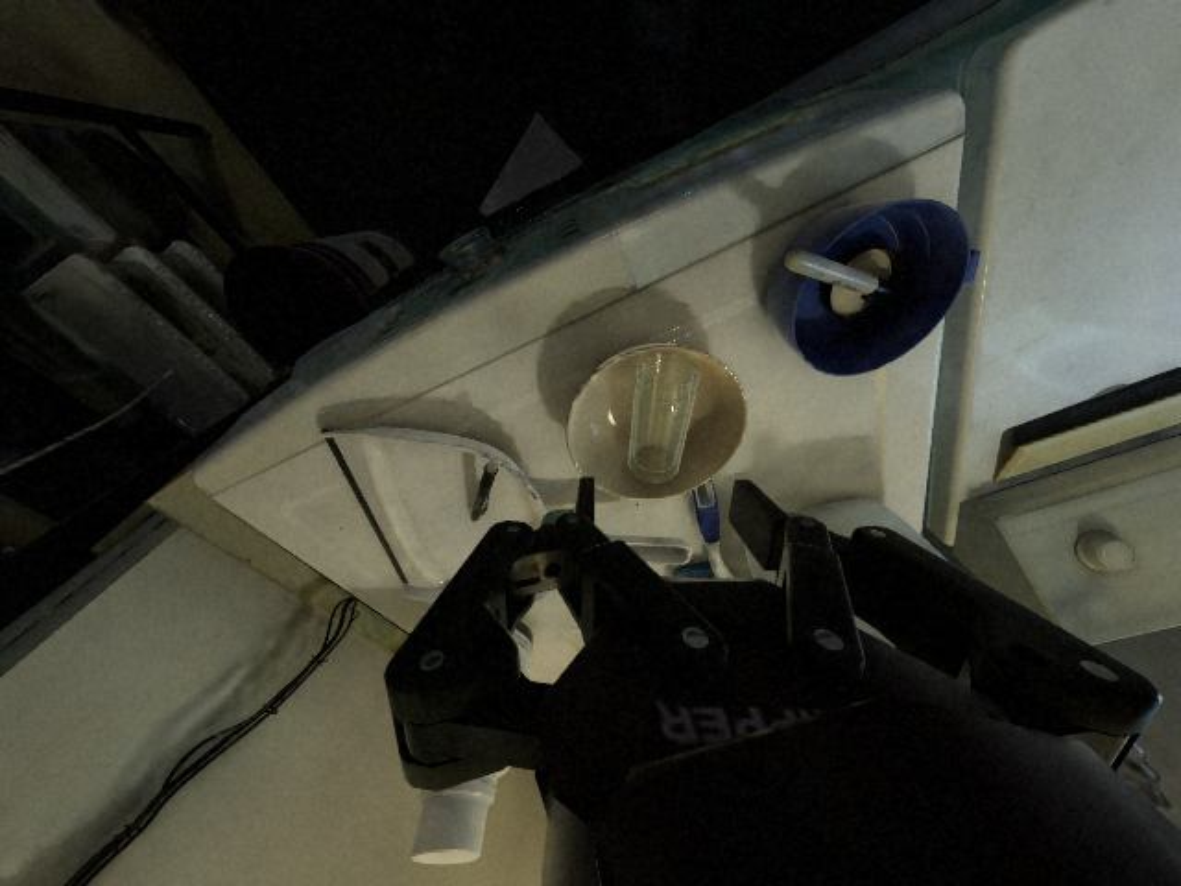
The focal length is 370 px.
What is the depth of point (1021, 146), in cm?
29.8
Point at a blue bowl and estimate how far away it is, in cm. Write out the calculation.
Position in the image: (932, 272)
Edges: (814, 221), (928, 334)
Apparent span = √((928 - 814)² + (334 - 221)²) = 161 px
Physical span ≈ 11.1 cm
Distance from the camera = focal length · physical span / apparent span = 370 · 11.1 / 161 = 25.5 cm
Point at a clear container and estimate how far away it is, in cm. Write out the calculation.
Position in the image: (656, 434)
Edges: (646, 481), (672, 352)
Apparent span = √((672 - 646)² + (481 - 352)²) = 132 px
Physical span ≈ 10.7 cm
Distance from the camera = focal length · physical span / apparent span = 370 · 10.7 / 132 = 30.0 cm
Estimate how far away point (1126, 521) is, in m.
0.45
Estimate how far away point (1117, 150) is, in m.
0.30
